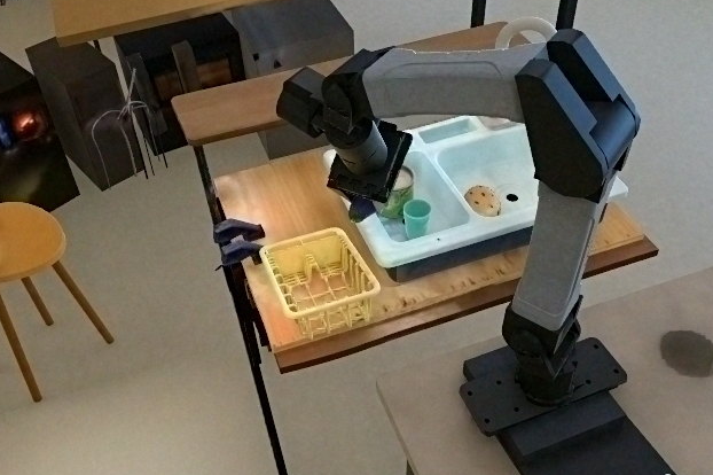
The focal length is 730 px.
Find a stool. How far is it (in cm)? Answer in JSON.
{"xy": [16, 250], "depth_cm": 160.3}
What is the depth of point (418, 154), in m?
1.16
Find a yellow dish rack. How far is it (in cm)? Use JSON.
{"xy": [303, 252], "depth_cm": 108.1}
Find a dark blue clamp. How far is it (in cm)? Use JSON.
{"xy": [221, 228], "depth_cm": 111.8}
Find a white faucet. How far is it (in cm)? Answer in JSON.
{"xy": [514, 28], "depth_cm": 109.0}
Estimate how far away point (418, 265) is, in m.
1.03
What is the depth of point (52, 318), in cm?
201.4
